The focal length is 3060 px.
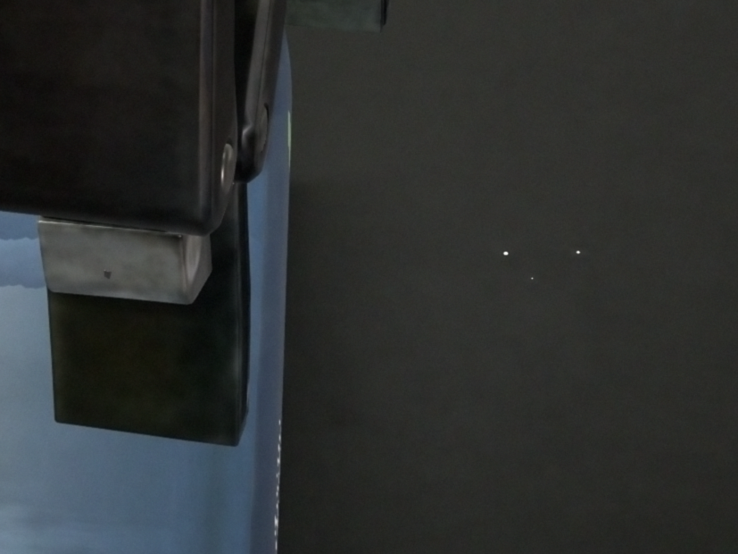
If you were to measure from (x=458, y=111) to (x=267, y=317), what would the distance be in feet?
0.417

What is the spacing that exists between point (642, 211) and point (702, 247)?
0.048ft

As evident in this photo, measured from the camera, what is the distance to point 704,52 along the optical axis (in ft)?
1.972

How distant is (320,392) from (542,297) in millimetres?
47

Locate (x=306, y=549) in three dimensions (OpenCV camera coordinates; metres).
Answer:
(-0.010, 0.043, 0.480)

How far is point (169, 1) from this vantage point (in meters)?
0.280

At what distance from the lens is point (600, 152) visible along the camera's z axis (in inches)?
22.52

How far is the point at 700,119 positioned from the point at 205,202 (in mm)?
303

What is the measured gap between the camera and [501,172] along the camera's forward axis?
566 millimetres

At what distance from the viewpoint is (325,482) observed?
49.3 centimetres

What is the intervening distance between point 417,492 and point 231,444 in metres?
0.154

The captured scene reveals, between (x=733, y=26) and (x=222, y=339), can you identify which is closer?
(x=222, y=339)

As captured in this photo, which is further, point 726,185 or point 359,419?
point 726,185

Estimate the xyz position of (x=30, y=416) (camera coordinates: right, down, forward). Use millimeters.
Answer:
(-48, 20, 434)

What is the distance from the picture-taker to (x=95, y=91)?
28.6 cm

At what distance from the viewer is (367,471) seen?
1.628 ft

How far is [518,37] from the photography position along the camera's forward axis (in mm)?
604

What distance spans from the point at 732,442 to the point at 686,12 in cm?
13.5

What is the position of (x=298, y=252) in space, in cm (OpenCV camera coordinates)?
(-1.3, -0.4, 54.4)

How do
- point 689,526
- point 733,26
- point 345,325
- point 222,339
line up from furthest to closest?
point 733,26 > point 345,325 > point 689,526 > point 222,339

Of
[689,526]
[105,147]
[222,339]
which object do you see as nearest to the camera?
[105,147]

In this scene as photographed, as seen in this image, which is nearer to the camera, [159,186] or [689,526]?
[159,186]

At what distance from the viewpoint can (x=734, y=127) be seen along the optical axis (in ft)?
1.903
